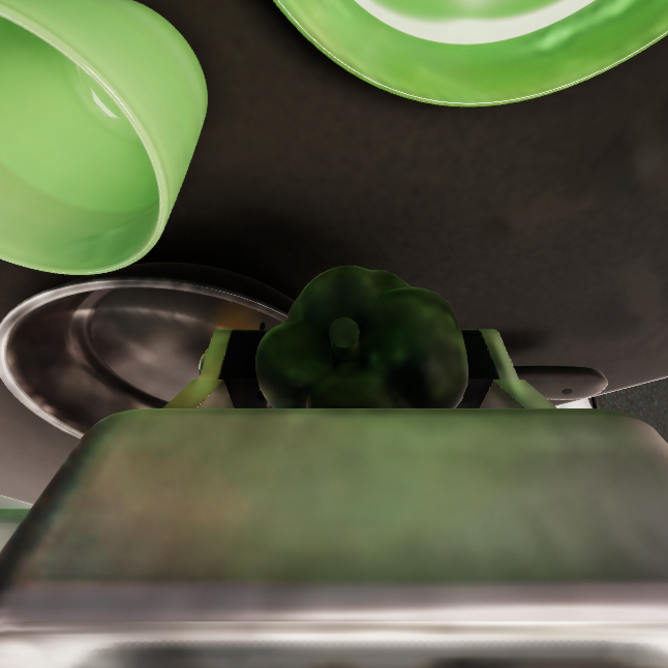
Please determine whether point x=646, y=325 is closer to the camera than point x=385, y=274.
(A) Yes
(B) No
(B)
Is it point x=566, y=57 or point x=248, y=128 that's farther from the camera?
(A) point x=248, y=128
(B) point x=566, y=57
(A)
Point x=329, y=287 — depth?
(A) 0.092 m
(B) 0.049 m
(A)
Quick one: depth of point x=214, y=244?
(A) 0.207 m
(B) 0.322 m
(A)
Point x=566, y=57 to point x=248, y=128, how far?
(A) 0.132 m
(B) 0.075 m
(A)
Point x=391, y=299 is how far from the camera?
(A) 0.086 m
(B) 0.171 m
(C) 0.342 m
(A)
How far is point x=391, y=299 located from point x=329, y=287?
0.016 m
